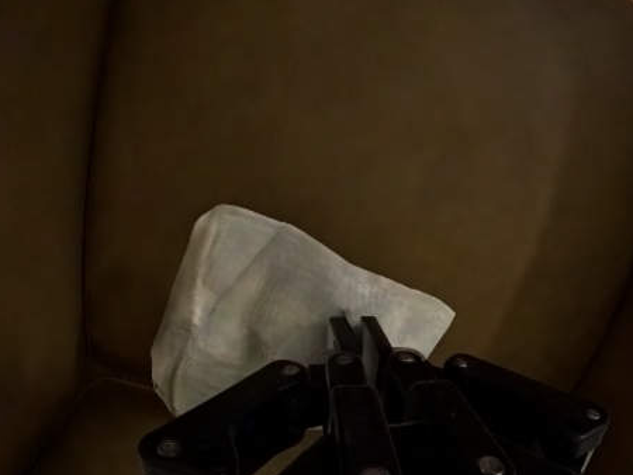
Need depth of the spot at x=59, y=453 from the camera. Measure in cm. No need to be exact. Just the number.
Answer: 22
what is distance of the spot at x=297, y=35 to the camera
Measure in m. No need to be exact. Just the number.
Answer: 0.23
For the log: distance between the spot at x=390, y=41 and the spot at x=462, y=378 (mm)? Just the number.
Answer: 212
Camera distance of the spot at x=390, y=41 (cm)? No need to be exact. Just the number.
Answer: 23
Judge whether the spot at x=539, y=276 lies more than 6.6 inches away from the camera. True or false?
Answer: True
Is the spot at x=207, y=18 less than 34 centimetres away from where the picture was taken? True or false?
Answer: True
